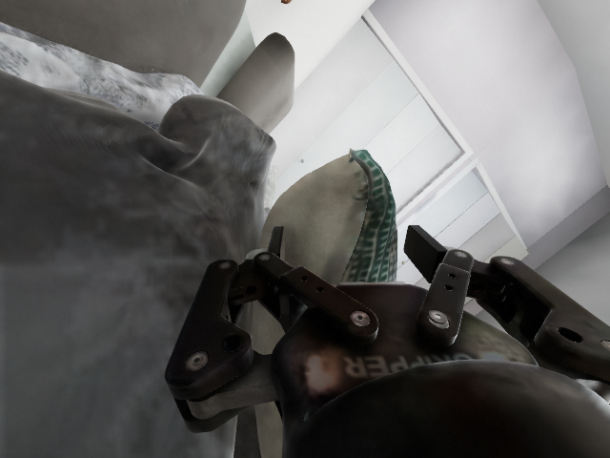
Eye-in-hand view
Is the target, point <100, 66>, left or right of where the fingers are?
left
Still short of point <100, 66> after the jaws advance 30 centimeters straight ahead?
No.
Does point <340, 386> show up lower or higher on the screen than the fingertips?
Lower.
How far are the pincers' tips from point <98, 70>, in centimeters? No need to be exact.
32
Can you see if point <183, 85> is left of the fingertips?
Yes.
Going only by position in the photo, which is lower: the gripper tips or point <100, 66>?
The gripper tips.
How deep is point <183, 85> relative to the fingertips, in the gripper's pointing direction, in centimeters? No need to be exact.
30
